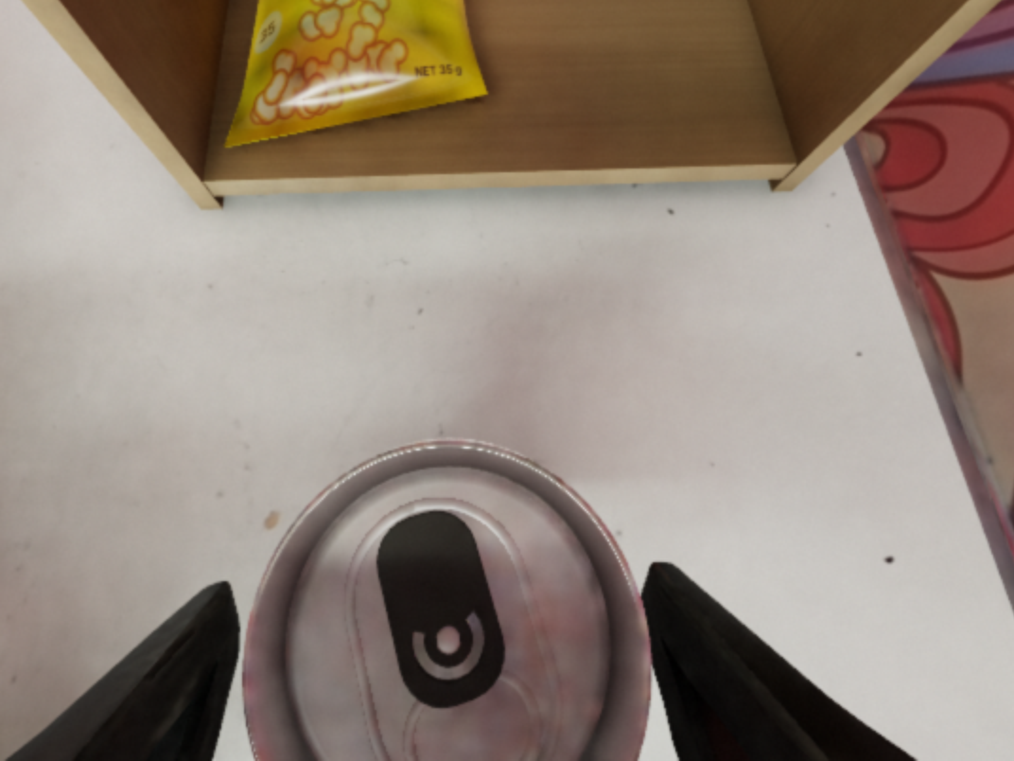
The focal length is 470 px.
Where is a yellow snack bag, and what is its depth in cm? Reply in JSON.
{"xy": [362, 42], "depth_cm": 22.2}
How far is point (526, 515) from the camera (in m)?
0.070
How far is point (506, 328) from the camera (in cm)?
23.2
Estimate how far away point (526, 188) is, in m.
0.257
